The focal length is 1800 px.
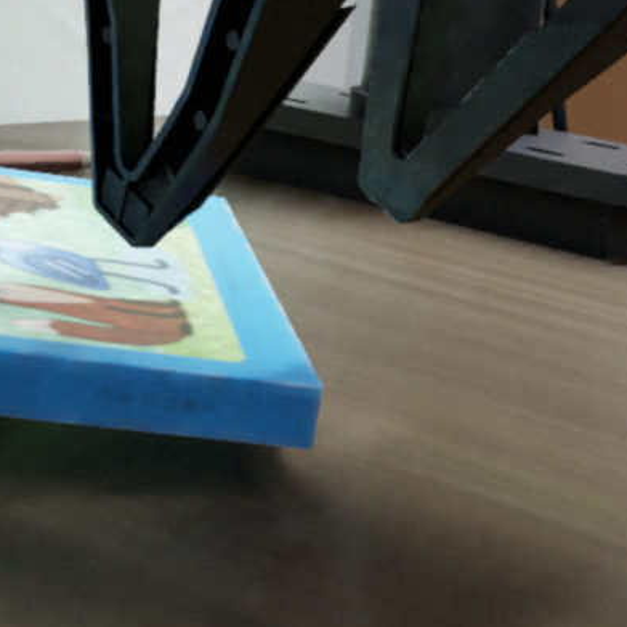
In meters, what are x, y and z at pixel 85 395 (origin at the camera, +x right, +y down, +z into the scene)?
(-0.041, 0.015, 0.325)

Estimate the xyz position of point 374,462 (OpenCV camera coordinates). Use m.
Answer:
(0.012, 0.030, 0.360)

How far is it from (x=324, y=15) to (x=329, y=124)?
0.393m

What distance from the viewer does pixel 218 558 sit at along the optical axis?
0.987 feet

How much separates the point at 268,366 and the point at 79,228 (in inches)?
3.68

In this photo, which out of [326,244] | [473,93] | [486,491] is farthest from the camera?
[326,244]

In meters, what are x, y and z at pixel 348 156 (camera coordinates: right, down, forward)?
(0.013, -0.057, 0.647)

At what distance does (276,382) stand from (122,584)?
5.9 centimetres

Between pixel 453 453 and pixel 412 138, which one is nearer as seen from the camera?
pixel 412 138

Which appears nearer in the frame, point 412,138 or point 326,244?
point 412,138

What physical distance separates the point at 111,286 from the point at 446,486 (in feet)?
0.268

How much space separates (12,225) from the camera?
0.407m

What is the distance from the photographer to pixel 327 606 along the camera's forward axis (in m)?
0.286

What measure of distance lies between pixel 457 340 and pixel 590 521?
13.0 centimetres

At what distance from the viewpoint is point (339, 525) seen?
32.3 centimetres

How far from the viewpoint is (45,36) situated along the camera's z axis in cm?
74.5

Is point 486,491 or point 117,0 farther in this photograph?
point 486,491

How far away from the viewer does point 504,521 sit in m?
0.334

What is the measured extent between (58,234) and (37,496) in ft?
0.327

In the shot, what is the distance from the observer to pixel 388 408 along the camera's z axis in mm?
398

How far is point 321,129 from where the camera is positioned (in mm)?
649

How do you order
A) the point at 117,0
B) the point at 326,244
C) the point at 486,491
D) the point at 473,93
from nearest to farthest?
the point at 117,0 < the point at 473,93 < the point at 486,491 < the point at 326,244

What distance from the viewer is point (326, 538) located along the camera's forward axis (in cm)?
31.6
